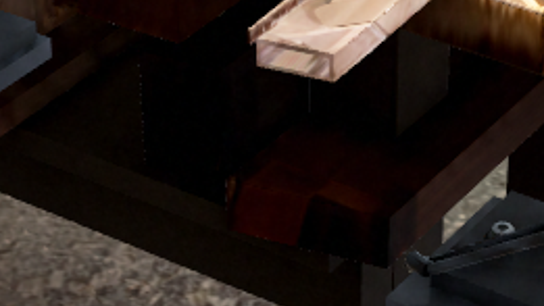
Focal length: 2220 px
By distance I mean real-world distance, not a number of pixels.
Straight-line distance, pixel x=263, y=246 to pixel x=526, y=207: 0.5 metres.
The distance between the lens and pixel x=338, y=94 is 1.5 metres.
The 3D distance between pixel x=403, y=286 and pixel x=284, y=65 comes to 0.2 metres.
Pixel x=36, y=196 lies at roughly 1.7 metres from the camera.
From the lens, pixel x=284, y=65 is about 1.2 metres away.
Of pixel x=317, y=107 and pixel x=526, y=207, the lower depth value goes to pixel x=526, y=207.
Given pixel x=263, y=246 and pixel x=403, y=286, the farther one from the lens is pixel x=263, y=246.
